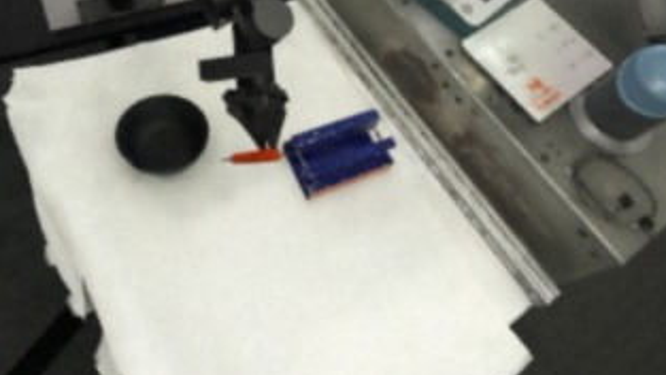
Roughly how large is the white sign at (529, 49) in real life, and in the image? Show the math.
Real span: about 20.0 cm
Edges: (497, 17), (574, 93)
Span in the image = sqrt((574 - 497)^2 + (93 - 17)^2) = 108 px
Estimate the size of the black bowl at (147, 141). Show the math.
Real span: about 17.1 cm
Edges: (114, 135), (207, 135)
Span in the image = 207 - 114 = 93 px
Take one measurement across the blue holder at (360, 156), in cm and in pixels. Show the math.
Real span: about 12.3 cm
Edges: (331, 123), (353, 182)
Span in the image = sqrt((353 - 331)^2 + (182 - 123)^2) = 63 px
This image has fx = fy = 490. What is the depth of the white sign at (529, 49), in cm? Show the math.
Distance from the camera = focal length * real span / span in the image = 490 * 20.0 / 108 = 90.7 cm
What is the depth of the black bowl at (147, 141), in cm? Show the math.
Distance from the camera = focal length * real span / span in the image = 490 * 17.1 / 93 = 90.1 cm
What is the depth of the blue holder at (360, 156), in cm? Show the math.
Distance from the camera = focal length * real span / span in the image = 490 * 12.3 / 63 = 95.7 cm
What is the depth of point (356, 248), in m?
0.921
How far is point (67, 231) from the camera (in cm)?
83.5
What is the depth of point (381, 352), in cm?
83.8
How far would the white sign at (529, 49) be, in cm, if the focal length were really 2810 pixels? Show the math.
Distance from the camera = focal length * real span / span in the image = 2810 * 20.0 / 108 = 520.4 cm
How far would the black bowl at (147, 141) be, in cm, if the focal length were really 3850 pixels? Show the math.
Distance from the camera = focal length * real span / span in the image = 3850 * 17.1 / 93 = 707.9 cm
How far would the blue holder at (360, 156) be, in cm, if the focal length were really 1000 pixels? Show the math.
Distance from the camera = focal length * real span / span in the image = 1000 * 12.3 / 63 = 195.2 cm
